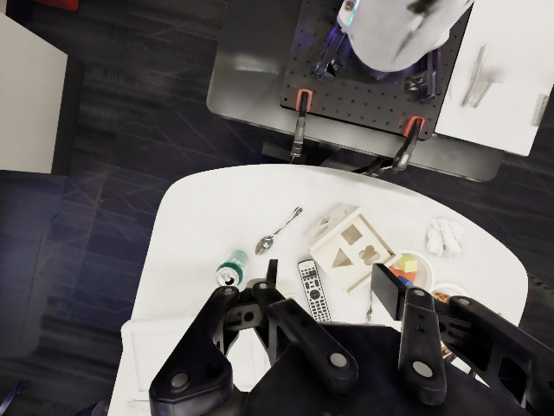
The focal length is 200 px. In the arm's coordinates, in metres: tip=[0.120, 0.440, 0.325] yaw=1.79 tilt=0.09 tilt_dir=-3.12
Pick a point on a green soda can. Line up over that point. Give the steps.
Green soda can: at (238, 260)
Going straight down, the gripper lands at: (294, 212)
Error right in the image ≈ -0.140 m
Error up in the image ≈ -0.114 m
Image right, in the arm's axes = (cos(yaw), sin(yaw)) = (cos(1.79), sin(1.79)) = (-0.217, 0.976)
Image up, in the arm's axes = (-sin(yaw), cos(yaw)) = (-0.976, -0.217)
Move = error right × image right + error up × image up = -0.140 × (-0.217, 0.976) + (-0.114) × (-0.976, -0.217) = (0.142, -0.112) m
New position = tip + move = (0.120, 0.440) + (0.142, -0.112) = (0.262, 0.328) m
Distance to move = √(0.142² + (-0.112)²) = 0.181 m
Lined up already (within 0.02 m)? 0.181 ≥ 0.02, so no
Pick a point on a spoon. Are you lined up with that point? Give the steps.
Spoon: at (259, 250)
Going straight down, the gripper lands at: (294, 212)
Error right in the image ≈ -0.095 m
Error up in the image ≈ -0.106 m
Image right, in the arm's axes = (cos(yaw), sin(yaw)) = (cos(1.79), sin(1.79)) = (-0.217, 0.976)
Image up, in the arm's axes = (-sin(yaw), cos(yaw)) = (-0.976, -0.217)
Move = error right × image right + error up × image up = -0.095 × (-0.217, 0.976) + (-0.106) × (-0.976, -0.217) = (0.124, -0.070) m
New position = tip + move = (0.120, 0.440) + (0.124, -0.070) = (0.244, 0.370) m
Distance to move = √(0.124² + (-0.070)²) = 0.142 m
Lined up (within 0.02 m)? 0.142 ≥ 0.02, so no
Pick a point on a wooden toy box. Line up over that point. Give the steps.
Wooden toy box: at (351, 272)
Going straight down, the gripper lands at: (294, 212)
Error right in the image ≈ 0.123 m
Error up in the image ≈ -0.115 m
Image right, in the arm's axes = (cos(yaw), sin(yaw)) = (cos(1.79), sin(1.79)) = (-0.217, 0.976)
Image up, in the arm's axes = (-sin(yaw), cos(yaw)) = (-0.976, -0.217)
Move = error right × image right + error up × image up = 0.123 × (-0.217, 0.976) + (-0.115) × (-0.976, -0.217) = (0.086, 0.145) m
New position = tip + move = (0.120, 0.440) + (0.086, 0.145) = (0.206, 0.585) m
Distance to move = √(0.086² + 0.145²) = 0.169 m
Lined up already (within 0.02 m)? 0.169 ≥ 0.02, so no
